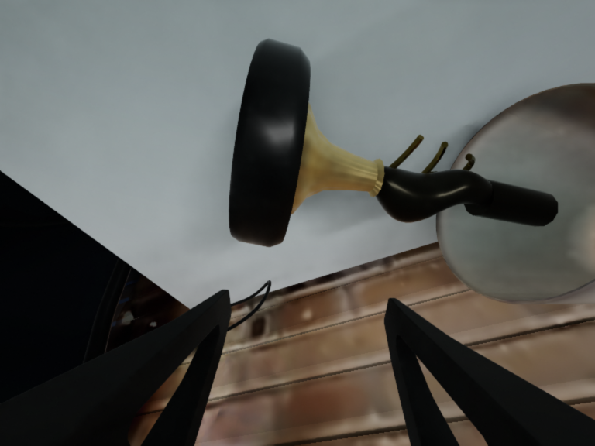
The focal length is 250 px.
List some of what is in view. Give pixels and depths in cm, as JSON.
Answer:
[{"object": "table lamp", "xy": [535, 162], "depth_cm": 25.6}]

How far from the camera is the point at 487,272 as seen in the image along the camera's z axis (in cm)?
25.0

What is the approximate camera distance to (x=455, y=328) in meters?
0.29

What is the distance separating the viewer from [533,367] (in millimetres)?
240

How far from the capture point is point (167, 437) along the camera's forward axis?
78 millimetres

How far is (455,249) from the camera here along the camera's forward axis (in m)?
0.27

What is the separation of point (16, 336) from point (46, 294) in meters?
0.08

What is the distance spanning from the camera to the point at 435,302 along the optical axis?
317 mm

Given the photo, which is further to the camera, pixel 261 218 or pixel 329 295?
pixel 329 295

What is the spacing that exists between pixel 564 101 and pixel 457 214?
4.97 inches

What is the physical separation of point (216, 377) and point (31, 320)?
0.39 metres

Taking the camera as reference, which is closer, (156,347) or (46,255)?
(156,347)

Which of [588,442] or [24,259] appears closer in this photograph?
[588,442]

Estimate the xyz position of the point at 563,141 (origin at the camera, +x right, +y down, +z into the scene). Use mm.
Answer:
(244, -75, 231)

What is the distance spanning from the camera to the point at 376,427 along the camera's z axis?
262 millimetres

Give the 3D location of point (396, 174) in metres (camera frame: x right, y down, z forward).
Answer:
(0.078, -0.038, 0.198)

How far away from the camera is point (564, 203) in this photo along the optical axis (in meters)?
0.28

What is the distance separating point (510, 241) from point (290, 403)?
318 mm
